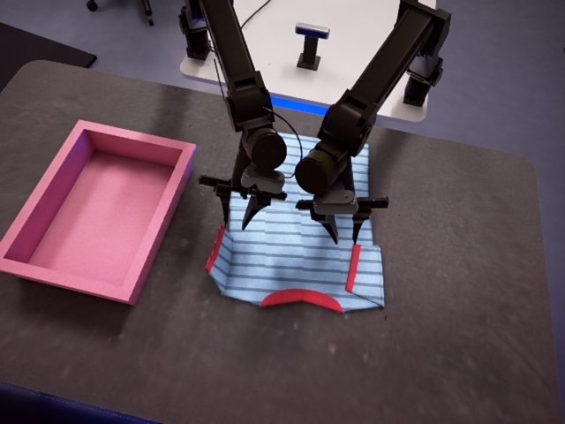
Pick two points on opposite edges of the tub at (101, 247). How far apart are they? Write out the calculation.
Actual size: about 27.6 cm
Edges: (38, 182), (164, 235)
Size in pixels = sqrt((164 - 38)^2 + (235 - 182)^2) = 137 px
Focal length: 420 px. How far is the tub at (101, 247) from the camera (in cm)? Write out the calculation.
Depth = focal length * actual size / size in pixels = 420 * 27.6 / 137 = 84.6 cm
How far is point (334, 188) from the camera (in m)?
0.71
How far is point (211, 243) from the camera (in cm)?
90.0
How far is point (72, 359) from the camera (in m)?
0.77
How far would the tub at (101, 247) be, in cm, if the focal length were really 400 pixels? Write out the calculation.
Depth = focal length * actual size / size in pixels = 400 * 27.6 / 137 = 80.6 cm
